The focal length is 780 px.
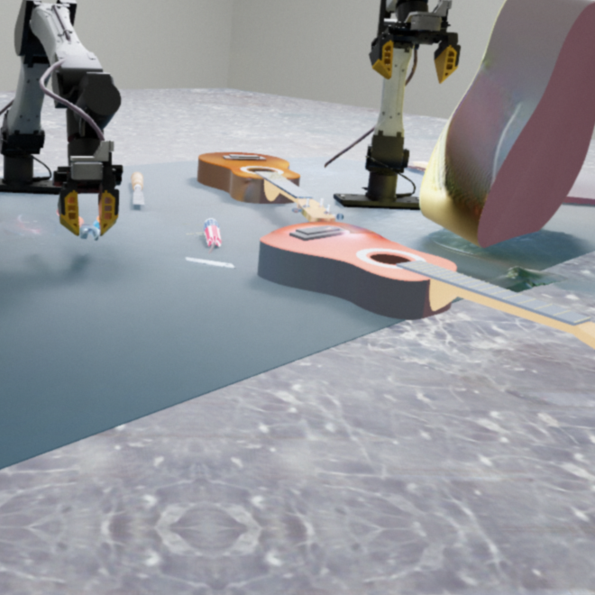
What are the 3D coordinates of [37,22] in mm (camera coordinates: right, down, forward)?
(-443, -470, 1250)

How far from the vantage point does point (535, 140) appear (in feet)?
4.638

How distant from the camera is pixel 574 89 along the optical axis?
1.433m

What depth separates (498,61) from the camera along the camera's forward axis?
4.500 ft

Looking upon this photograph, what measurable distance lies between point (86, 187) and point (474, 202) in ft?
2.224

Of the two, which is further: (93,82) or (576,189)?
(576,189)

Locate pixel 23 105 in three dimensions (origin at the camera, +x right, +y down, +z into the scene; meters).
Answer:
(-0.530, -0.371, 1.434)

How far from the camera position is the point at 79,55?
1.171 metres

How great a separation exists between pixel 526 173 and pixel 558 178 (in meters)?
0.168

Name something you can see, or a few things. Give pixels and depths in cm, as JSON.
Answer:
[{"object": "large acoustic guitar", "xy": [527, 85], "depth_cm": 135.0}, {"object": "small orange guitar", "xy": [268, 182], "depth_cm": 164.5}]

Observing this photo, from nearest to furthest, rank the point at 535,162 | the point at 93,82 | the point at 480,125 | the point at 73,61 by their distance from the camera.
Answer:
the point at 93,82 < the point at 73,61 < the point at 480,125 < the point at 535,162

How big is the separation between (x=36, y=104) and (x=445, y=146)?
0.777m

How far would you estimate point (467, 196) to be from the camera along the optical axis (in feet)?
4.629

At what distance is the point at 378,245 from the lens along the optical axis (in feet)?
4.005

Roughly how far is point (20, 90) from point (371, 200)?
0.786 meters

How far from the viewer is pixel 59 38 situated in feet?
3.918

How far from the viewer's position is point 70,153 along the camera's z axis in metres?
1.126

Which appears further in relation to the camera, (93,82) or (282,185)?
(282,185)
